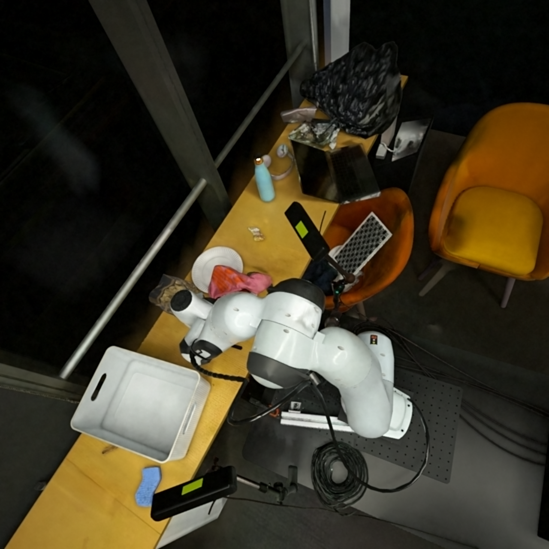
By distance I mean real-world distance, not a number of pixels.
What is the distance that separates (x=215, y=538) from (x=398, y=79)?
2447 millimetres

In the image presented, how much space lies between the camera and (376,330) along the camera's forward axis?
1.35 m

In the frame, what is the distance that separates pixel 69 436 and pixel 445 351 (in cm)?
141.9

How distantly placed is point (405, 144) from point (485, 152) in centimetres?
49.4

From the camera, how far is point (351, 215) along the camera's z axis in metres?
1.88

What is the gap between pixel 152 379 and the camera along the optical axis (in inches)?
54.76

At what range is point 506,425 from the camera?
1.16m

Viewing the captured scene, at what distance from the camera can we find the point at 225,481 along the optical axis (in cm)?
68.5

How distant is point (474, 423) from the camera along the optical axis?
1.18 m

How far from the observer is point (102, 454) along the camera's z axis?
130.6 centimetres

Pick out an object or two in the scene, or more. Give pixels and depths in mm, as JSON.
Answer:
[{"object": "blue sponge", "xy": [150, 479], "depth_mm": 1227}, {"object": "laptop", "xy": [324, 176], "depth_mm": 1662}, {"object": "bag", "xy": [340, 94], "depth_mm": 1783}, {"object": "white storage box", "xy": [162, 423], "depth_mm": 1312}]

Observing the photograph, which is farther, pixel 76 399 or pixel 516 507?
pixel 76 399

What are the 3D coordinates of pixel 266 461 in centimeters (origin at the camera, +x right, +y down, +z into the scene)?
(-2.5, 62.4, 121.0)

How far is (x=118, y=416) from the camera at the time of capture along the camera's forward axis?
1348mm

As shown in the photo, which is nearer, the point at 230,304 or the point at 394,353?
the point at 230,304

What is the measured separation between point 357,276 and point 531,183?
1.00 meters

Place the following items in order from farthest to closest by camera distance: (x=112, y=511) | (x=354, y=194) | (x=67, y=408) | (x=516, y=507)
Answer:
(x=354, y=194) > (x=67, y=408) > (x=112, y=511) > (x=516, y=507)

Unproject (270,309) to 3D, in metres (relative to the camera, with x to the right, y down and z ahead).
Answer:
(-0.008, 0.068, 0.696)
